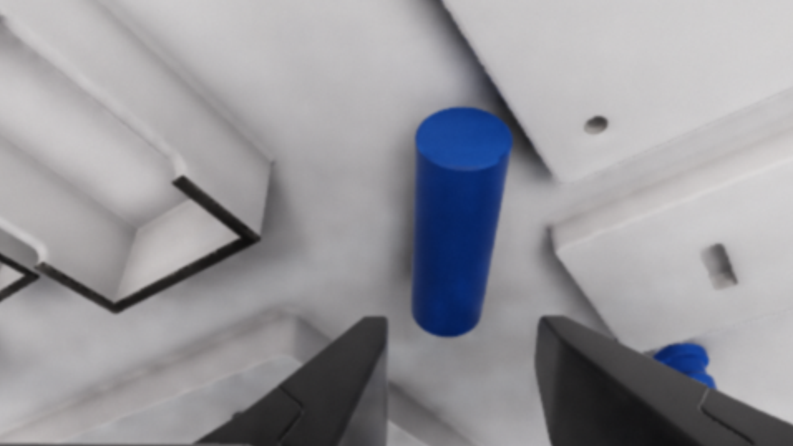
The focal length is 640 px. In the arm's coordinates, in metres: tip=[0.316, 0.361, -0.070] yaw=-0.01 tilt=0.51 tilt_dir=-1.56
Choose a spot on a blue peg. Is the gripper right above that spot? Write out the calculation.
Blue peg: pixel (481, 150)
Where the gripper would land: (454, 270)
Gap right in the picture ≈ 0.003 m
Gap up in the picture ≈ 0.026 m
Picture right, in the arm's axes = (cos(yaw), sin(yaw)) = (cos(-0.01), sin(-0.01)) = (1.000, -0.010)
Picture up, in the arm's axes = (-sin(yaw), cos(yaw)) = (0.010, 1.000)
Move = gap right × picture right + gap up × picture up = 0.003 × (1.000, -0.010) + 0.026 × (0.010, 1.000) = (0.003, 0.026) m
New position = tip + move = (0.316, 0.361) + (0.003, 0.026) = (0.319, 0.387) m
Distance to move = √(0.003² + 0.026²) = 0.026 m
Lined up (within 0.02 m)? 0.026 ≥ 0.02, so no
